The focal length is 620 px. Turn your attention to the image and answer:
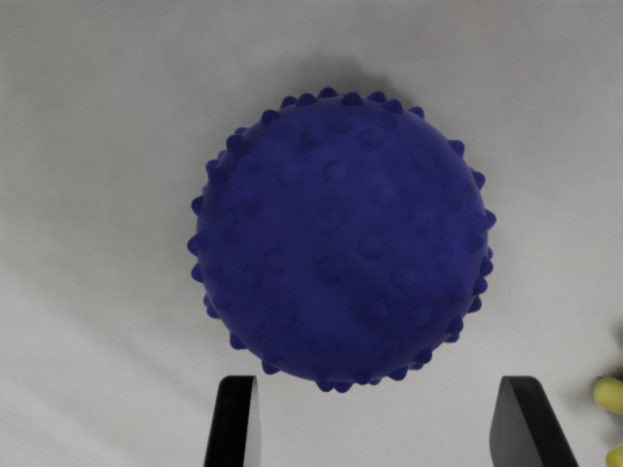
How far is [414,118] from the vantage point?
160 mm

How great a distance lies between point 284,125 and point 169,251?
0.321 feet

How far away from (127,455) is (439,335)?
0.637 feet

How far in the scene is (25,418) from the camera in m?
0.276

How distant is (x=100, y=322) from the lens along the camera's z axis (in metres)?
0.248

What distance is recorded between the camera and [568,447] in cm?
10.2

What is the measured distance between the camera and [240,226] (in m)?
0.147

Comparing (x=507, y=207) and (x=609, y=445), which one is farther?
(x=609, y=445)

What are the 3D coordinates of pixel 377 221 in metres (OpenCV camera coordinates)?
(0.015, -0.003, 0.138)

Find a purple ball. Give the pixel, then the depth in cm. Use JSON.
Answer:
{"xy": [323, 271], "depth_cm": 13.6}

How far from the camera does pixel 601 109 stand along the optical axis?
0.203 m

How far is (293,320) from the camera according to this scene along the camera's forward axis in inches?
5.65

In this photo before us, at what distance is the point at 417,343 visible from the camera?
152 mm

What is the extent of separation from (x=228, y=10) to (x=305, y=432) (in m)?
0.185

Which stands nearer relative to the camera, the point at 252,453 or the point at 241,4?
the point at 252,453

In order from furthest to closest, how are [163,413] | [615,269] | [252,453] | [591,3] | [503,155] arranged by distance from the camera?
[163,413] > [615,269] > [503,155] > [591,3] > [252,453]

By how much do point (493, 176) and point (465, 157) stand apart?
13mm

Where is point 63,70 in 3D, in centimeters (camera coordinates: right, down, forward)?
(-7.9, -5.2, 19.7)
